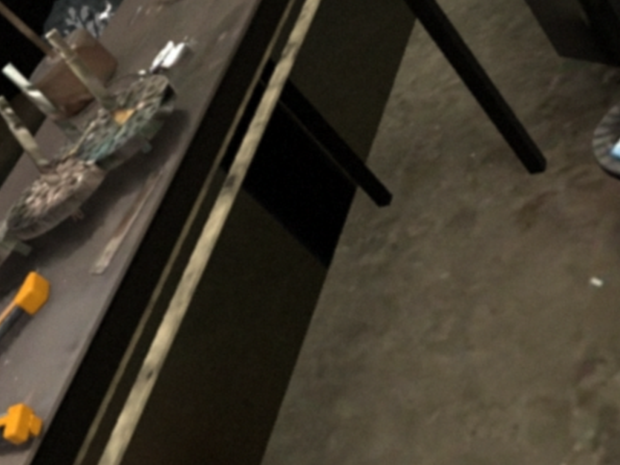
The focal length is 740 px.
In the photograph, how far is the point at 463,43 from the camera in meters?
1.250

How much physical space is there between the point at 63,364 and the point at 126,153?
20.2 centimetres

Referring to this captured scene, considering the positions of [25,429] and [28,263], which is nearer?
[25,429]

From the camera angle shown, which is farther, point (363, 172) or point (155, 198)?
point (363, 172)

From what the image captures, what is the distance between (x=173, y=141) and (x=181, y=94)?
90 millimetres

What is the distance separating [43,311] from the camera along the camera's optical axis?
2.180 ft

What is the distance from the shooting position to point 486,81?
1.290 metres

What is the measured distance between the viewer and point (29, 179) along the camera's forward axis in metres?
0.953

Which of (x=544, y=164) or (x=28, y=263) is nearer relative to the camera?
(x=28, y=263)

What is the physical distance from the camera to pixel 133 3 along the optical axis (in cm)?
118.2

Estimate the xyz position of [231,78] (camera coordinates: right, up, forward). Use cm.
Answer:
(-8.2, 16.2, 76.6)

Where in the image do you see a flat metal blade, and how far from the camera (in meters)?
[147,187], 0.678 meters

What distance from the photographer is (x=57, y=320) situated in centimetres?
63.4

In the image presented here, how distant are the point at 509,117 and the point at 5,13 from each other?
854 mm

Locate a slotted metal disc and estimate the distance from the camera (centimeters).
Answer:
(45,201), 69.4 centimeters

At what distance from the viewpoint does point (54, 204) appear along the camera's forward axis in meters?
0.672

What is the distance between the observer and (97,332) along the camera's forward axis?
59.2cm

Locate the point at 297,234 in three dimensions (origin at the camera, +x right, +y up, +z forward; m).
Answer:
(-0.031, -0.005, 1.745)

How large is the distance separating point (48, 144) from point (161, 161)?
0.373 meters
